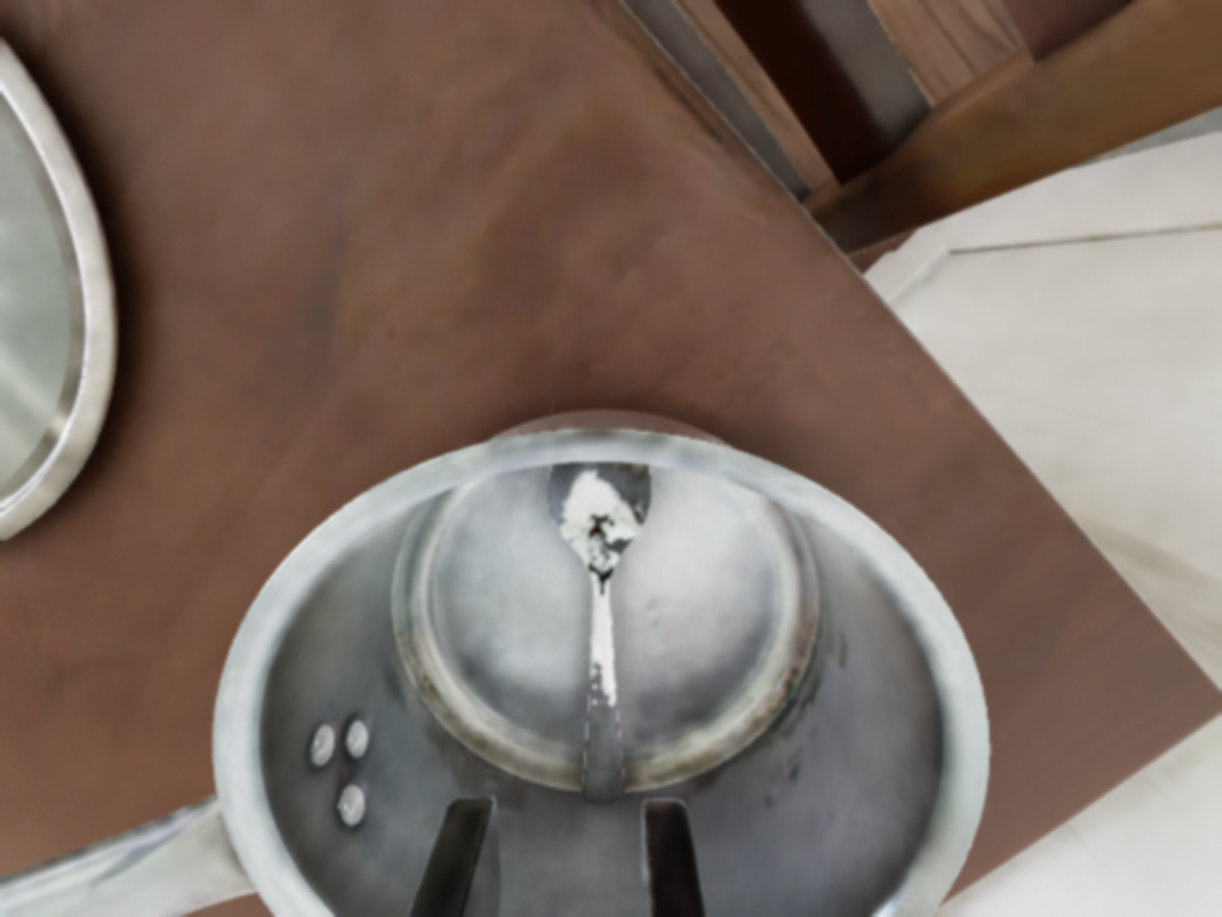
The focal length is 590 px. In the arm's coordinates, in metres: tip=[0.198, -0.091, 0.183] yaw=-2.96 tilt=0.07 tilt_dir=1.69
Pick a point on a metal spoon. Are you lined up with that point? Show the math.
Metal spoon: at (602, 495)
Spot straight below the gripper: (590, 573)
Error right in the image: about 0.004 m
Error up in the image: about 0.024 m
Image right, in the arm's axes = (cos(yaw), sin(yaw)) = (cos(-2.96), sin(-2.96)) = (-0.984, -0.181)
Image up, in the arm's axes = (-sin(yaw), cos(yaw)) = (0.181, -0.984)
Move = error right * image right + error up * image up = 0.004 * (-0.984, -0.181) + 0.024 * (0.181, -0.984) = (0.000, -0.024) m
Target = tip + move = (0.198, -0.091) + (0.000, -0.024) = (0.198, -0.115) m
Distance to move = sqrt(0.000^2 + (-0.024)^2) = 0.024 m
Lined up (within 0.02 m)? 0.024 >= 0.02, so no
